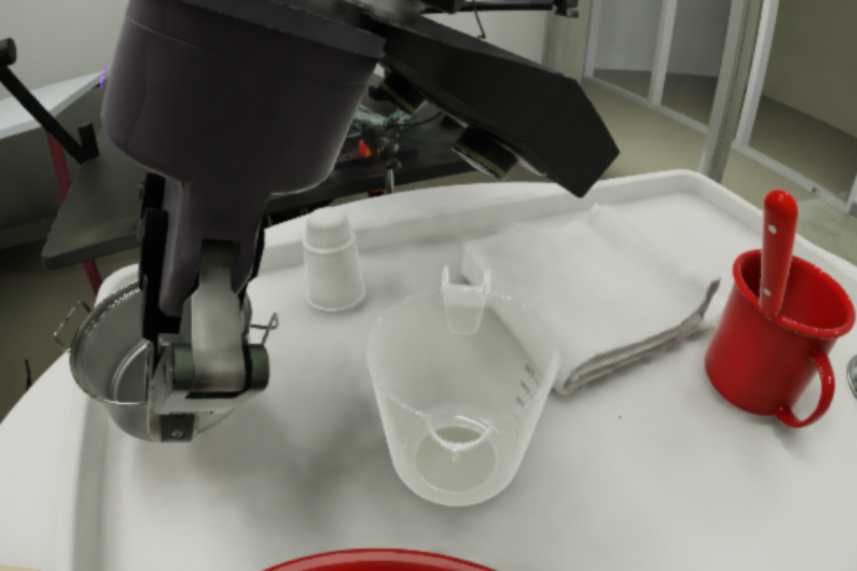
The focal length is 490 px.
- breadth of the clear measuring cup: 93 millimetres
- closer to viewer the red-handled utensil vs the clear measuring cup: the red-handled utensil
